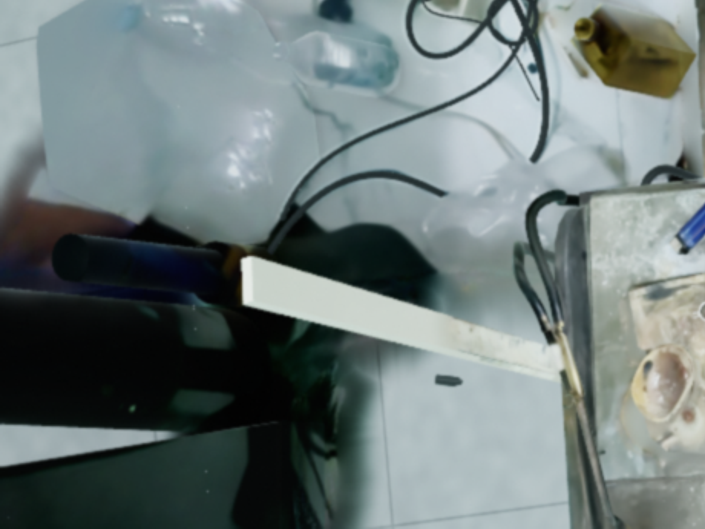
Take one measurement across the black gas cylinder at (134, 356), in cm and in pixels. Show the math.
Actual size ≈ 17.7 cm
Endpoints: (132, 429), (137, 300)
Size in the image = √((137 - 132)² + (429 - 300)²) = 129 px
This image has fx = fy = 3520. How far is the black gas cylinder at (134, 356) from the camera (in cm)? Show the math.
Distance = focal length · actual size / size in the image = 3520 · 17.7 / 129 = 483.0 cm
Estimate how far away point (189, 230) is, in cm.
511.7
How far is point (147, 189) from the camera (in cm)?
514.9
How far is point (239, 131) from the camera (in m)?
5.068
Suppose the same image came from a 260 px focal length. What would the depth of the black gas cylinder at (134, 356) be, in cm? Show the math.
Distance = focal length · actual size / size in the image = 260 · 17.7 / 129 = 35.7 cm
